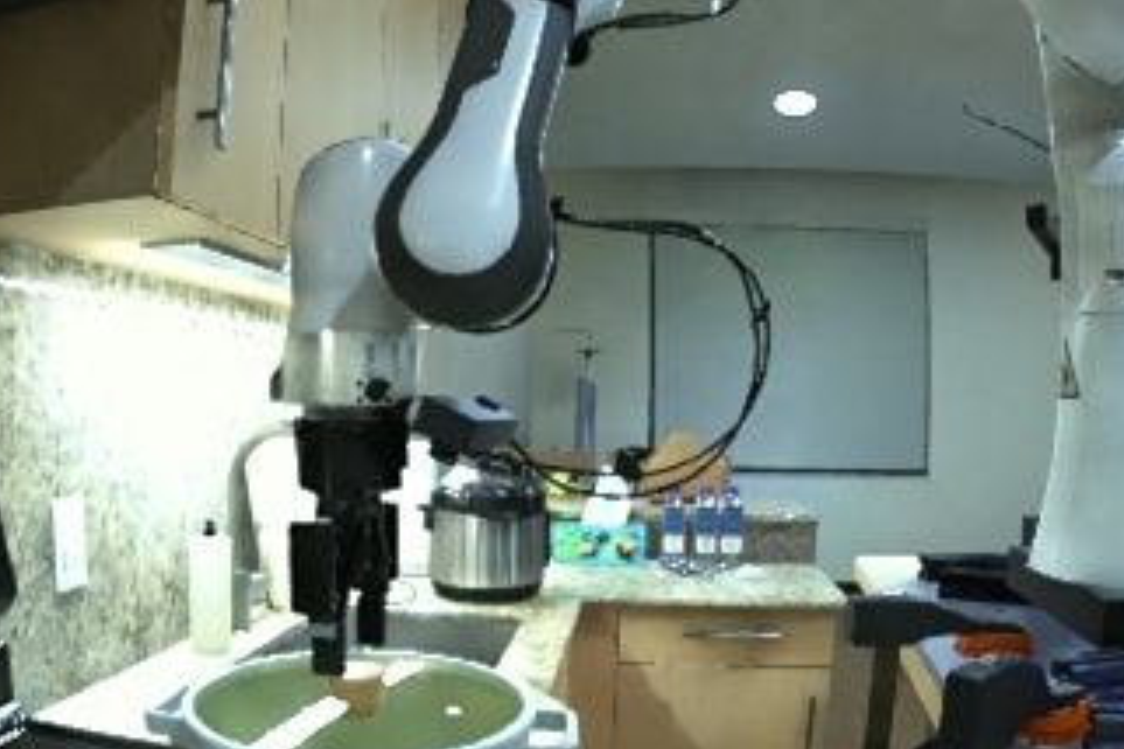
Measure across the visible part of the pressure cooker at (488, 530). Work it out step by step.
Physical size ≈ 24.9 cm
Edges: (423, 530), (548, 530)
Size in the image = 548 - 423 = 125 px
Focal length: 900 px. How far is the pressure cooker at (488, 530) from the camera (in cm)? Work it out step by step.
Distance = focal length × physical size / size in the image = 900 × 24.9 / 125 = 179.3 cm
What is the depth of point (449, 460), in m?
0.546
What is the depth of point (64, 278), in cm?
108.4
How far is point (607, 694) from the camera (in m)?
1.856
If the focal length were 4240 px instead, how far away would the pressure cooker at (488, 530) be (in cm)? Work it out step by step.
Distance = focal length × physical size / size in the image = 4240 × 24.9 / 125 = 844.6 cm
